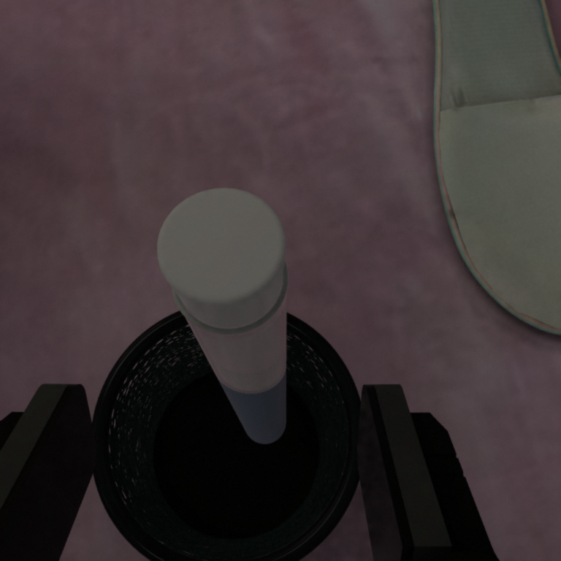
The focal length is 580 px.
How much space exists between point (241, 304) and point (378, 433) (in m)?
0.033

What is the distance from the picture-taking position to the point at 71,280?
0.305 metres

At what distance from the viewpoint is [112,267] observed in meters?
0.309

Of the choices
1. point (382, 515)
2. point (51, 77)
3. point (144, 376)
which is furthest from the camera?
point (51, 77)

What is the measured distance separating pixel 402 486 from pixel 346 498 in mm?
105

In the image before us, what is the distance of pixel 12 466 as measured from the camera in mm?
89

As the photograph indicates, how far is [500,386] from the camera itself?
295 mm

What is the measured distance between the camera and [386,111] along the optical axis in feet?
1.156

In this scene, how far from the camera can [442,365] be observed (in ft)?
0.977

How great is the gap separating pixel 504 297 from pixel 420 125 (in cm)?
11.8

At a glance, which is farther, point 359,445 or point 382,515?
point 359,445

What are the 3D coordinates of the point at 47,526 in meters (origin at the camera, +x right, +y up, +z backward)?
(-0.038, -0.040, -0.094)

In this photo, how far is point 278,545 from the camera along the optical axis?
184 mm

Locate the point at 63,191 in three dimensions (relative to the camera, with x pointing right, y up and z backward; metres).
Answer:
(-0.122, 0.050, -0.323)

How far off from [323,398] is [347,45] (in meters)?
0.243

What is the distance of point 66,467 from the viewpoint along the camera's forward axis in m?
0.102

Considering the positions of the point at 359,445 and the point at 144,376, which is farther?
the point at 144,376

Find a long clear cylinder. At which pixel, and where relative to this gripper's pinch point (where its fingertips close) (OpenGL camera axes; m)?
(259, 386), offset (0.006, 0.003, -0.030)
